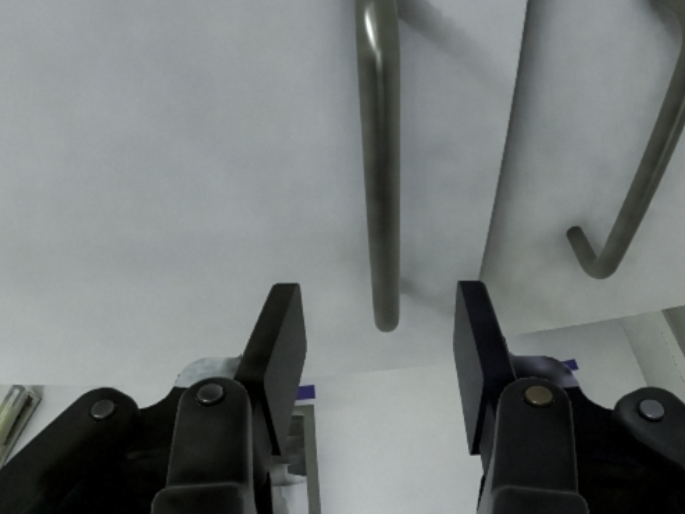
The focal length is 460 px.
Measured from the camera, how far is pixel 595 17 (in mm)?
101

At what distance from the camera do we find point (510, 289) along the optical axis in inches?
7.61

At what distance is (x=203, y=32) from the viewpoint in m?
0.095

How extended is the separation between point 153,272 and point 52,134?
0.064m

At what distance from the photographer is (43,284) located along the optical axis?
0.160 metres

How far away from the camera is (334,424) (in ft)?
2.242

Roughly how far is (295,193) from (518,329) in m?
0.147

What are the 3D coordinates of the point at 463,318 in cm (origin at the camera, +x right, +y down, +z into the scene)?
(2.6, 1.4, 9.7)

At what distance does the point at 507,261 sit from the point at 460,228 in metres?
0.044

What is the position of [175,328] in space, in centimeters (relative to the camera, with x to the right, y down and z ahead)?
(-7.1, 3.0, 18.5)

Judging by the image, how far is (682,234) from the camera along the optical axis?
17.1cm

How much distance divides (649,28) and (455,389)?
669 millimetres

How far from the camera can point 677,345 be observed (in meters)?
0.587

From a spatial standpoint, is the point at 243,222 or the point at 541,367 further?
the point at 243,222

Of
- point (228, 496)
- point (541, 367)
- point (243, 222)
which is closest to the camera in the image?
point (228, 496)

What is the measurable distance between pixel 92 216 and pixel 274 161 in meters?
0.065

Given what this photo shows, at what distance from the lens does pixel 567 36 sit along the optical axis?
10.6 centimetres

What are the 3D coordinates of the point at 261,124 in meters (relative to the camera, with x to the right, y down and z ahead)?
(-0.021, -0.035, 0.116)

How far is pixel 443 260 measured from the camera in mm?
159

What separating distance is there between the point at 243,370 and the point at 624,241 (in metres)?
0.121

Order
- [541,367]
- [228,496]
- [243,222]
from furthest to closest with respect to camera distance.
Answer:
[243,222]
[541,367]
[228,496]

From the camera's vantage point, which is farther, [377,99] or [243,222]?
[243,222]

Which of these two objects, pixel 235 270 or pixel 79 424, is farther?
pixel 235 270
